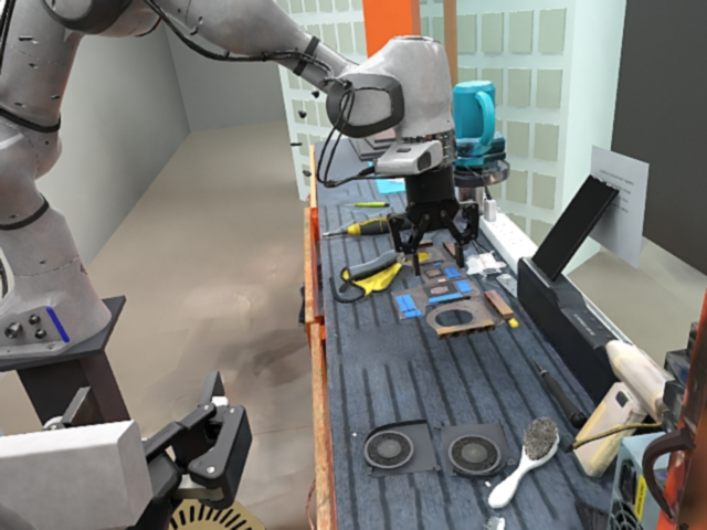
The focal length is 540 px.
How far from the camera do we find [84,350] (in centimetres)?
95.9

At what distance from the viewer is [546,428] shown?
2.194 feet

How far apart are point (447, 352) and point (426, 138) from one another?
0.335 m

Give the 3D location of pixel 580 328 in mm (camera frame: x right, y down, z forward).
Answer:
(311, 87, 743)

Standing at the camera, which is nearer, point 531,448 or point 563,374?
point 531,448

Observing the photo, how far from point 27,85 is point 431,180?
2.002 ft

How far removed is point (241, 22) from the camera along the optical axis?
2.416 feet

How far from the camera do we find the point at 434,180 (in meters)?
0.787

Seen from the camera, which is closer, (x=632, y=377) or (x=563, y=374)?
(x=632, y=377)

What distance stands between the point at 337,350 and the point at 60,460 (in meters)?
0.699

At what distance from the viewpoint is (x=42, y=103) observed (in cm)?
82.5

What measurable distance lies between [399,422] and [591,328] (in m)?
0.292

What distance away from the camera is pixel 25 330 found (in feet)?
3.161

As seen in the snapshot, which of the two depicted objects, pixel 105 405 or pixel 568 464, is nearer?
pixel 568 464

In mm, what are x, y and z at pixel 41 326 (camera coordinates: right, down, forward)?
(-553, 109, 959)

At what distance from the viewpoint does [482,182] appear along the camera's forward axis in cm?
118.0

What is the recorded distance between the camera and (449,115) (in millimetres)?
770
